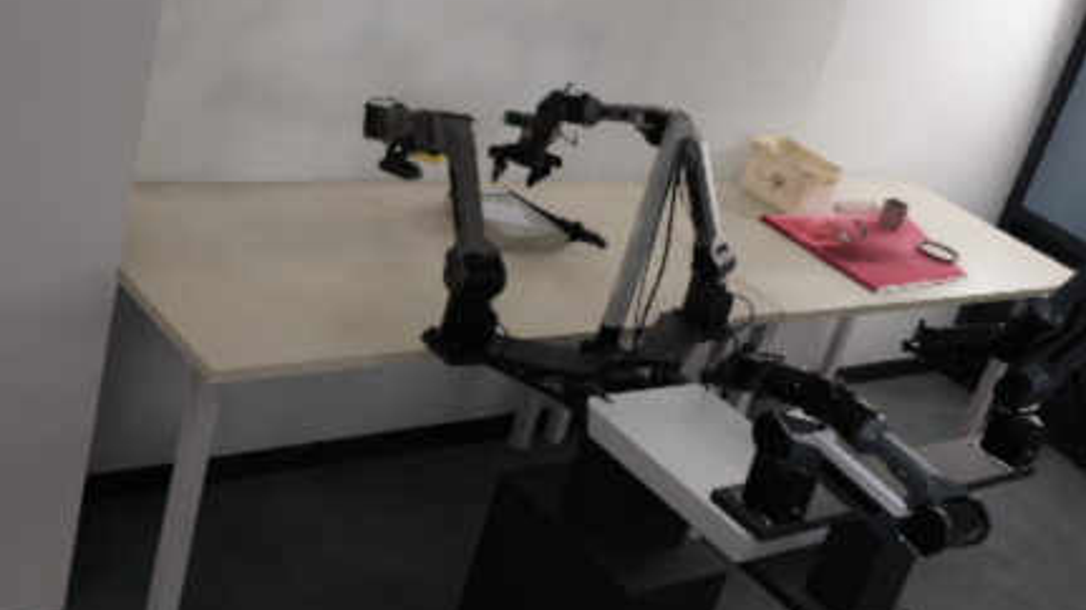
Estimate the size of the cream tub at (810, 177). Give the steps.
Physical span ≈ 25.0 cm
Edges: (748, 156), (832, 198)
Span in pixels = √((832 − 748)² + (198 − 156)²) = 94 px
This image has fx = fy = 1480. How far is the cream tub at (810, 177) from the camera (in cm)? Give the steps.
Depth = focal length × physical span / span in pixels = 1480 × 25.0 / 94 = 393.6 cm
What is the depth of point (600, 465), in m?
2.67
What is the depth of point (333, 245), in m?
2.88
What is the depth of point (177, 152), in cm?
289.7
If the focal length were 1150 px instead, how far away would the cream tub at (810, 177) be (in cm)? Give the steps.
Depth = focal length × physical span / span in pixels = 1150 × 25.0 / 94 = 305.9 cm
